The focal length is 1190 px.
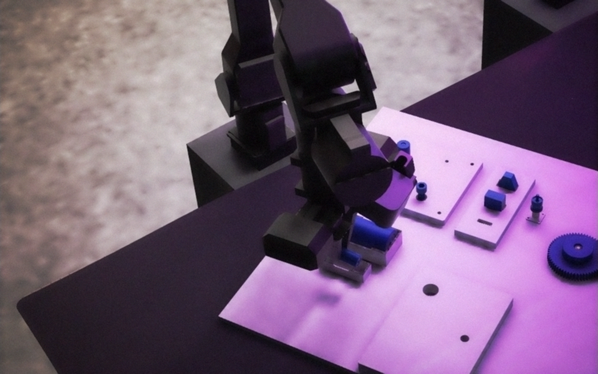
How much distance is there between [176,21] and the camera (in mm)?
2998

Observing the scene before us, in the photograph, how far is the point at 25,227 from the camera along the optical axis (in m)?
2.494

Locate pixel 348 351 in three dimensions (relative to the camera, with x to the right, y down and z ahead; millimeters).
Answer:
(51, 168, 1217)

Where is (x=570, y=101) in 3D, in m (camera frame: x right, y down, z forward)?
(0.339, -0.106, 1.486)

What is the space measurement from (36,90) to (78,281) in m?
1.590

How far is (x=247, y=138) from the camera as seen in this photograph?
1427mm

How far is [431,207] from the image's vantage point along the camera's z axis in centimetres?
134.8

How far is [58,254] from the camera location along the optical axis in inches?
95.64

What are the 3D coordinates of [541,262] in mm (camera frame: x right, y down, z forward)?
(262, 82, 1286)

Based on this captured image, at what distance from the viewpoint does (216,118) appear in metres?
2.708

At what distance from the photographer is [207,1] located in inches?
120.16

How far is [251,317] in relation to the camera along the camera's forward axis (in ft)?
4.136

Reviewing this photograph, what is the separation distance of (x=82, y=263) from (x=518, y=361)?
1.380 metres

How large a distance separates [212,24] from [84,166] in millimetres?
570

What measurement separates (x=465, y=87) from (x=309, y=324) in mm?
436

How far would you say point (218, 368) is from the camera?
1222 mm

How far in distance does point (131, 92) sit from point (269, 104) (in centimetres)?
145.4

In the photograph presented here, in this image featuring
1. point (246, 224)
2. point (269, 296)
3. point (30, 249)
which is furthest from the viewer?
point (30, 249)

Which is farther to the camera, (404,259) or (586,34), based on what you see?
(586,34)

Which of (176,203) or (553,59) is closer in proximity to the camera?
(553,59)

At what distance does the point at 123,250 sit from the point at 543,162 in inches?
19.68

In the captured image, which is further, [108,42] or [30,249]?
[108,42]

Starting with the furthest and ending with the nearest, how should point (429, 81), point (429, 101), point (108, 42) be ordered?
point (108, 42) → point (429, 81) → point (429, 101)
